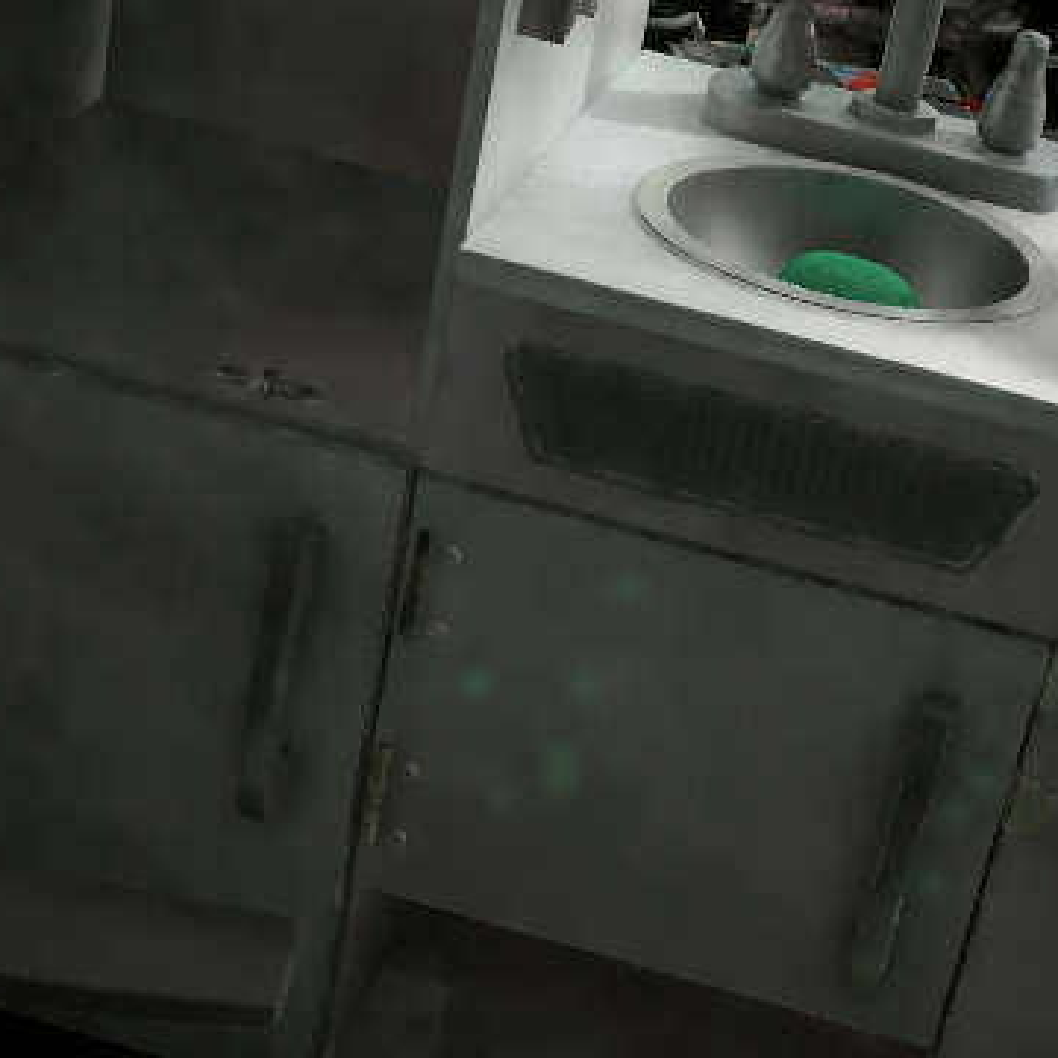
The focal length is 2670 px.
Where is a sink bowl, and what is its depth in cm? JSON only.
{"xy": [762, 201], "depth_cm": 108.9}
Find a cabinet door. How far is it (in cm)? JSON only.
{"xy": [527, 695], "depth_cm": 101.1}
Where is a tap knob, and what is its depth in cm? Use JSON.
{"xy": [1000, 116], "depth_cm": 110.8}
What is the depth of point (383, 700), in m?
1.02
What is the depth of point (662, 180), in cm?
104.0
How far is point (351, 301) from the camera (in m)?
1.10
